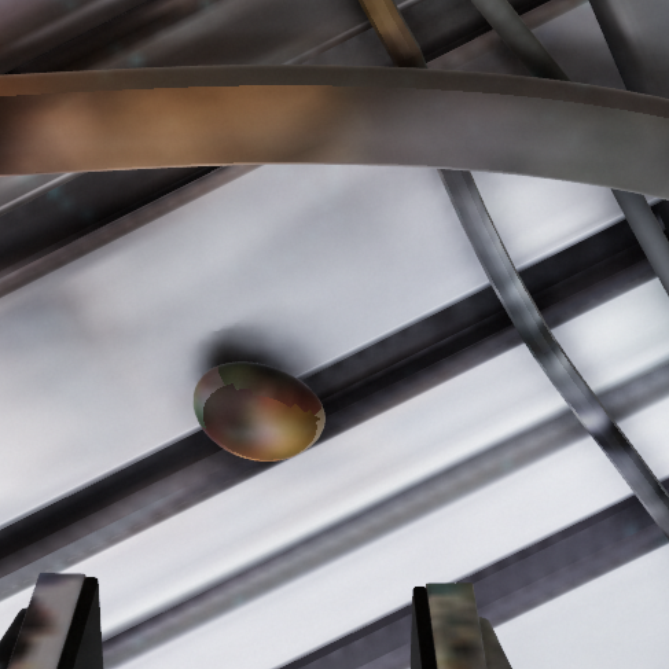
What's the range from the camera to the spot at pixel (x=515, y=77)? No need to be exact.
16 centimeters
What's the as-the-crow-flies distance from the spot at pixel (x=452, y=647) to the spot at pixel (x=206, y=415)? No need to be exact.
5 centimeters
Distance of the spot at pixel (x=646, y=25) from the lens? No need to be exact.
16 centimeters
In three-dimensional space, how far apart are the spot at pixel (x=55, y=625) and the spot at pixel (x=544, y=580)? No need to be exact.
9 centimeters
Let me know the depth of the spot at pixel (x=206, y=415). No need to be exact.
17 centimeters
Which object lies further away from the lens, the spot at pixel (x=55, y=625) or the spot at pixel (x=544, y=580)?
the spot at pixel (x=544, y=580)
What depth would a depth sensor at the camera report for the spot at pixel (x=452, y=647)? No need to be exact.
13 centimeters
The spot at pixel (x=515, y=77) is how far from the spot at pixel (x=646, y=25)? No need to be exact.
2 centimeters
